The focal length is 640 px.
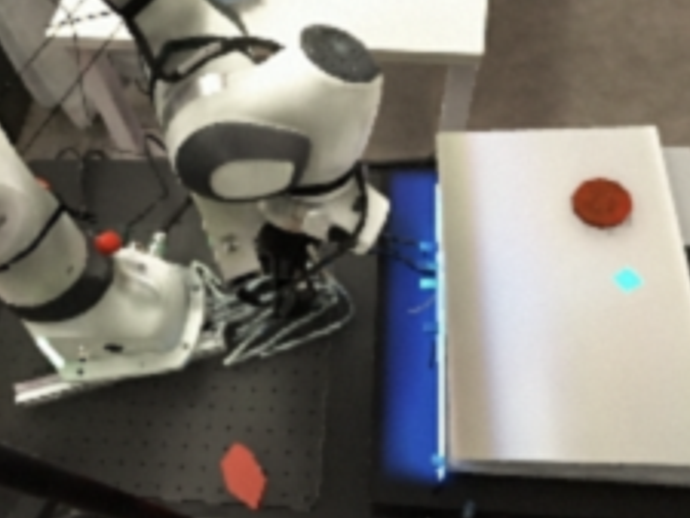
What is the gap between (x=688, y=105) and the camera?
1956 millimetres

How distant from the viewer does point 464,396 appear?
64.1 cm

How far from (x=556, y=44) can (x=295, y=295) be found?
1.73 metres

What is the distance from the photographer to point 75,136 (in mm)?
2005

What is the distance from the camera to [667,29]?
6.923 feet

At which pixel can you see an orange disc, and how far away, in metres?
(593, 206), 0.739 metres

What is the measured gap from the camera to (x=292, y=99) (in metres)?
0.50

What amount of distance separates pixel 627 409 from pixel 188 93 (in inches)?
19.56

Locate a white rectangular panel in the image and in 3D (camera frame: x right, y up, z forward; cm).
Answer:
(590, 338), at (24.7, -8.5, 66.9)

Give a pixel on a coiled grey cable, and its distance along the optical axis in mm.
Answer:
(249, 329), 812 mm

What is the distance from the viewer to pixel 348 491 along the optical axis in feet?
2.39

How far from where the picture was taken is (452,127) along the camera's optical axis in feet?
4.13

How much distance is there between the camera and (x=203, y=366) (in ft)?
2.63

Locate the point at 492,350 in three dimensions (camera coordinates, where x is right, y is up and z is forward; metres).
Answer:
(0.148, -0.098, 0.665)

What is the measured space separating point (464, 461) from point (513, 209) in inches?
11.47

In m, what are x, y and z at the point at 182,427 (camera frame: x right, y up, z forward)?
(-0.204, -0.211, 0.760)
